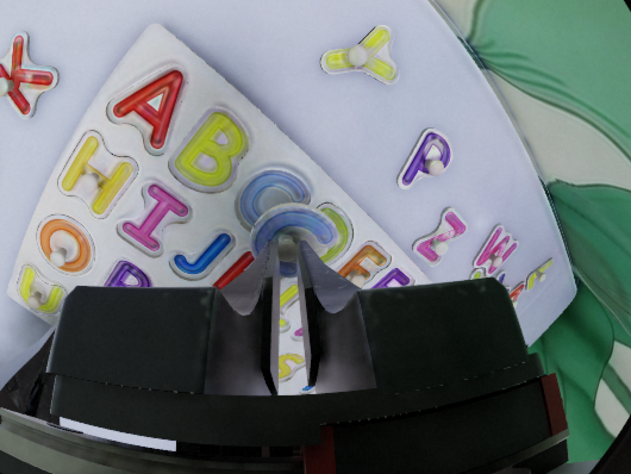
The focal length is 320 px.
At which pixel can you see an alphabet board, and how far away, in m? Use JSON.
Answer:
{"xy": [198, 238], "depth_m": 0.179}

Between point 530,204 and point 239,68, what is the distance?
26.3cm

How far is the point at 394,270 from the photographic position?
23.4 centimetres

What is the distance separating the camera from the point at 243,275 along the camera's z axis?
0.324ft

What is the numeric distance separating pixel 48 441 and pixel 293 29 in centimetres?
17.7

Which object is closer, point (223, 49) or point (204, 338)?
point (204, 338)

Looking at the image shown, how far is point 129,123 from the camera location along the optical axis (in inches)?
5.45

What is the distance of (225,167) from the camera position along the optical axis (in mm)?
165

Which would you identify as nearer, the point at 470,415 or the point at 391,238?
the point at 470,415

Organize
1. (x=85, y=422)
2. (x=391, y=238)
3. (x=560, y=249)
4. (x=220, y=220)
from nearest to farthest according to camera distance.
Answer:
1. (x=85, y=422)
2. (x=220, y=220)
3. (x=391, y=238)
4. (x=560, y=249)

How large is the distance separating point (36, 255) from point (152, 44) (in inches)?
6.16

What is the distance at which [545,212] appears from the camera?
25.8 centimetres

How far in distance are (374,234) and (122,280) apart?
17.2 centimetres

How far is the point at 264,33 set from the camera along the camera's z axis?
13.7 centimetres

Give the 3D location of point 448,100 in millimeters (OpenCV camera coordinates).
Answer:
(86, -85, 179)

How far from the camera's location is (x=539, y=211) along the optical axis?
0.835 ft

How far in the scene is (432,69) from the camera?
0.17m

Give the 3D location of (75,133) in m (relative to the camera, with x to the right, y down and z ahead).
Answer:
(-0.127, -0.053, 0.129)
